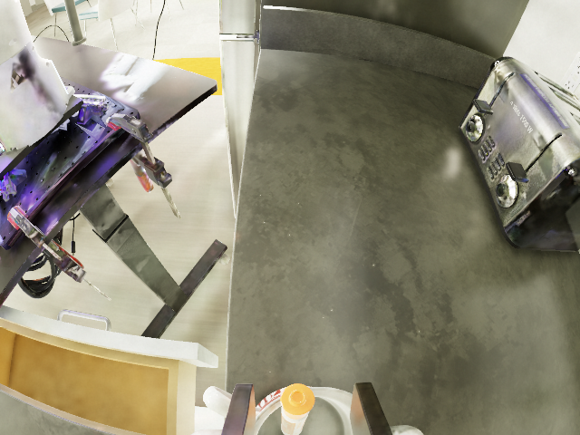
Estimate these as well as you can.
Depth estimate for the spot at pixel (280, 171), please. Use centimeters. Approx. 37 cm
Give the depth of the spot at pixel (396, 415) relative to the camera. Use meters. Approx. 0.23 m
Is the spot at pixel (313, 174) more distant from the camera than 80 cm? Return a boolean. False
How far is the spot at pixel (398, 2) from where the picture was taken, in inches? Approx. 19 in
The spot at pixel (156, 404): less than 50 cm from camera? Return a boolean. True
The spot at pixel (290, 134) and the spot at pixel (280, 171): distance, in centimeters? Approx. 8 cm
